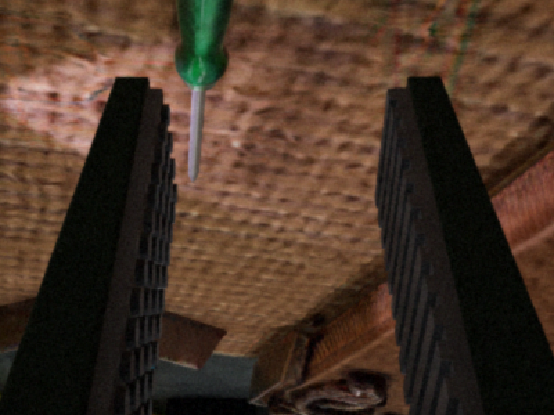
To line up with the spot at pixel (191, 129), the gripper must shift left.
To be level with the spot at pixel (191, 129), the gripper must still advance 104 mm.
